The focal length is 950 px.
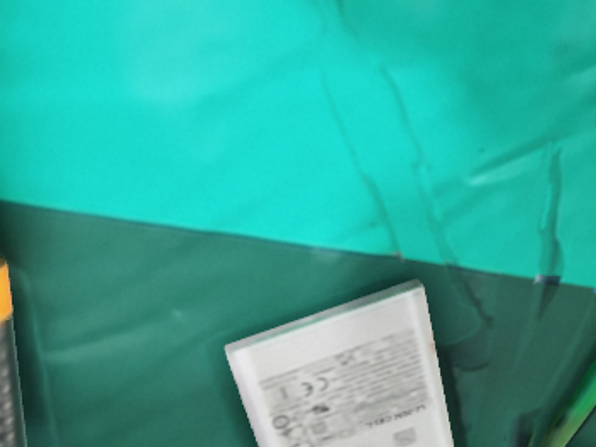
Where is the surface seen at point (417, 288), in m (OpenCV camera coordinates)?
(0.029, 0.016, 0.246)

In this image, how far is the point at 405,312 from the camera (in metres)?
0.249

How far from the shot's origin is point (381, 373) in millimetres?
257

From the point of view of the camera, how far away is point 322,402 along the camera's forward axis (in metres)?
0.257

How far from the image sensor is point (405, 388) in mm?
262

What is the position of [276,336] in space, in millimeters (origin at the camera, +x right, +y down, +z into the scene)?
(-6, 29, 243)

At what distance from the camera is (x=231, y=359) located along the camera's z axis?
242mm

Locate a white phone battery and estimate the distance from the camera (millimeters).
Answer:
[305, 407], 256 millimeters

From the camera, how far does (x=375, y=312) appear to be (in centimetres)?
24.6

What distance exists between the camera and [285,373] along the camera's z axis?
0.249 metres

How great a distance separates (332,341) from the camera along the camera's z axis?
247 mm
